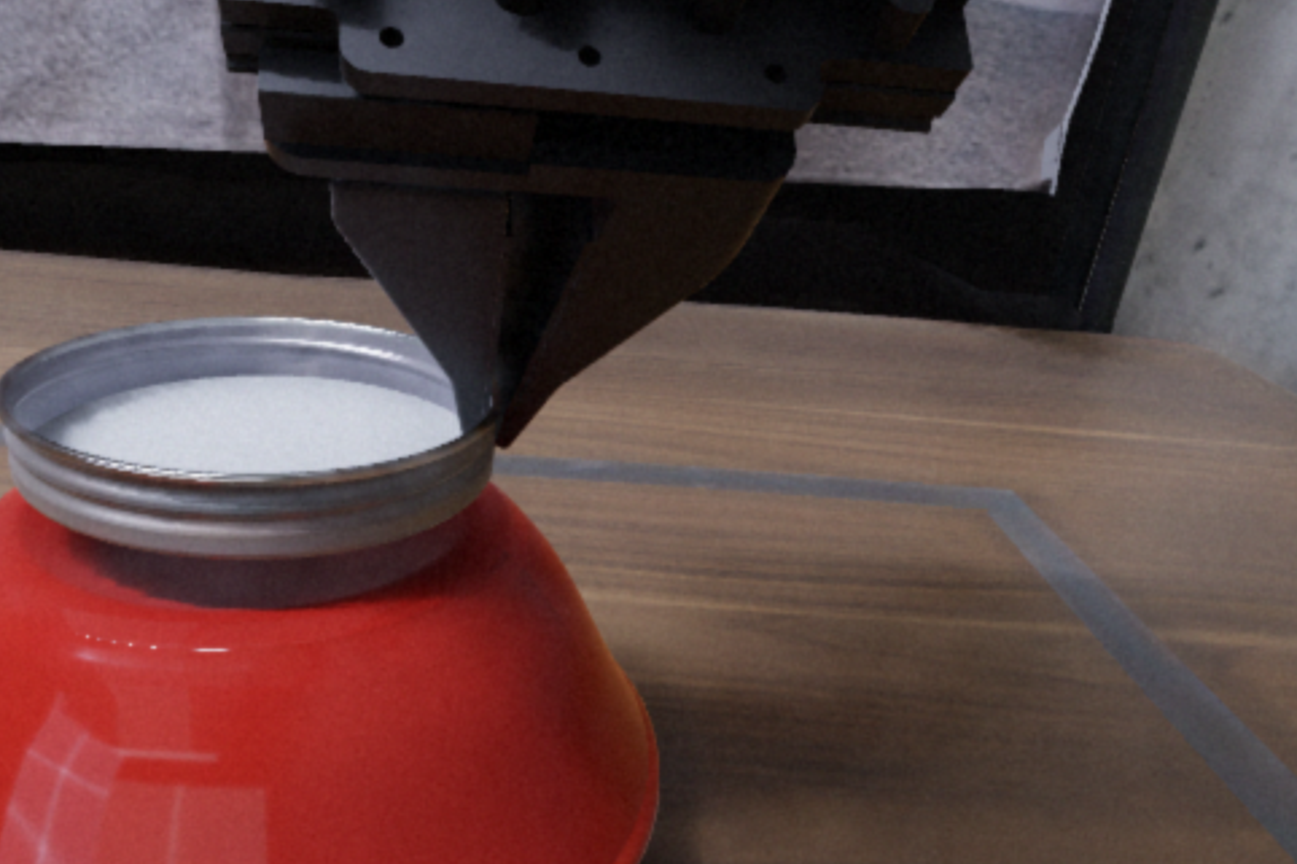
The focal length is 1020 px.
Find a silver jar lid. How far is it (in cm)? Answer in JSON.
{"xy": [230, 466], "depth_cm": 17.8}
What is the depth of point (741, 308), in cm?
60.1
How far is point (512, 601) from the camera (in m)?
0.178
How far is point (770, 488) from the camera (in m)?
0.382
